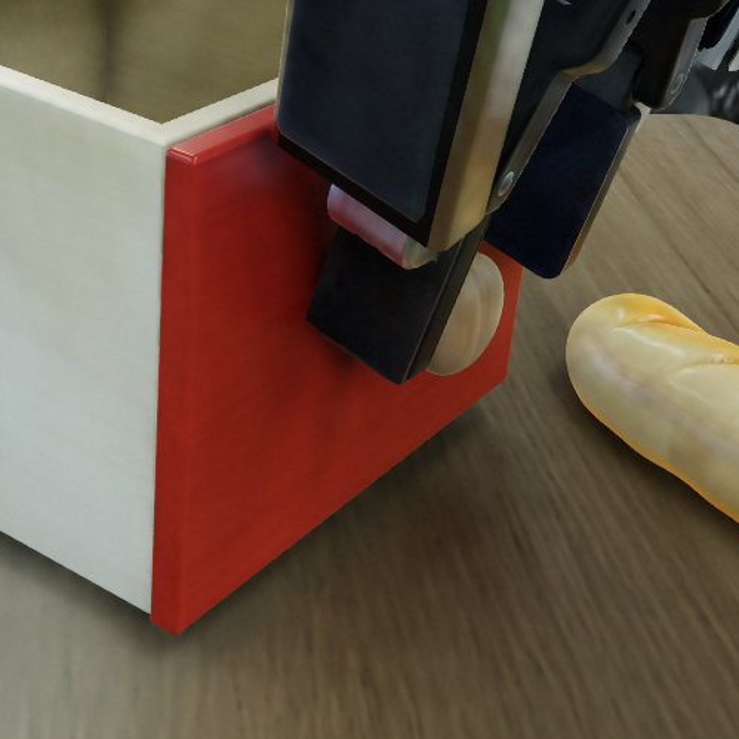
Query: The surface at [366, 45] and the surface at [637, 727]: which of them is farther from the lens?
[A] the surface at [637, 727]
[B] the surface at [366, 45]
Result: [A] the surface at [637, 727]
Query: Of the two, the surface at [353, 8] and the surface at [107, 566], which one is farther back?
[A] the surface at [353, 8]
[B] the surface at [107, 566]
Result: [B] the surface at [107, 566]
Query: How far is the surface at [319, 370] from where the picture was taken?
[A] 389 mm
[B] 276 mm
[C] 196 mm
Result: [B] 276 mm
